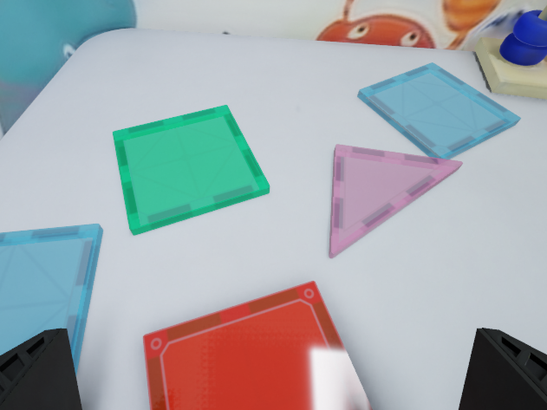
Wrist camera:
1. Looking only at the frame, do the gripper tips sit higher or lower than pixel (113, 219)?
lower
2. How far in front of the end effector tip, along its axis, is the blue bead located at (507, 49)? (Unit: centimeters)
18.4 centimeters
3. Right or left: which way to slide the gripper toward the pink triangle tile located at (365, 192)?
right
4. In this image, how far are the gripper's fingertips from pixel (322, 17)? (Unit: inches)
10.5 inches
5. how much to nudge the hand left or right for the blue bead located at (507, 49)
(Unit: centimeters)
right: 18.4 centimeters
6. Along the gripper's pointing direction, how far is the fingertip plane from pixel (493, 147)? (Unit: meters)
0.127 meters
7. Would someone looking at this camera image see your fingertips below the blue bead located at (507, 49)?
yes
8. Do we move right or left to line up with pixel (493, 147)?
right
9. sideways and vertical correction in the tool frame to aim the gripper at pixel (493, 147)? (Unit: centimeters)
right: 14.7 centimeters, up: 2.8 centimeters
